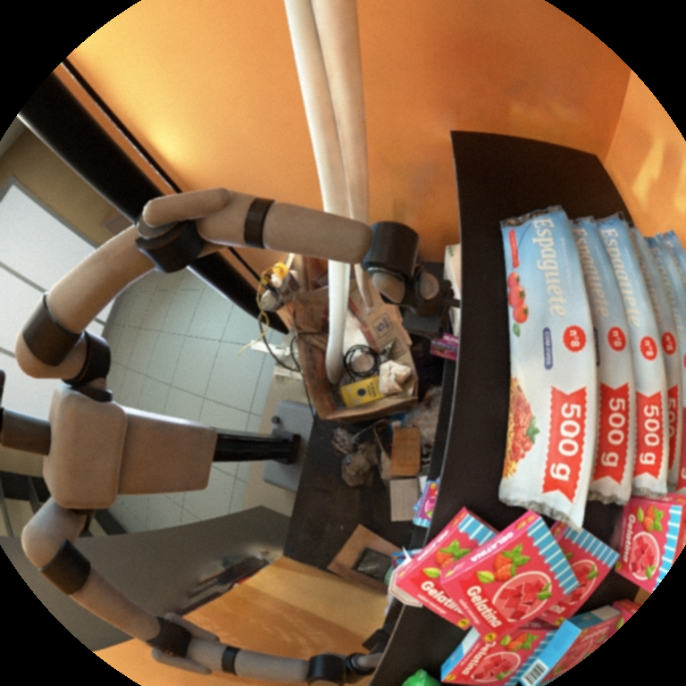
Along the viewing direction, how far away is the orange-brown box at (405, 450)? 0.826 m
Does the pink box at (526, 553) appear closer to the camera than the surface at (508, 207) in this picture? yes
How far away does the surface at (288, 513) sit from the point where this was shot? 1.376 m
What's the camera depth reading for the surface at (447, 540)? 0.167 m
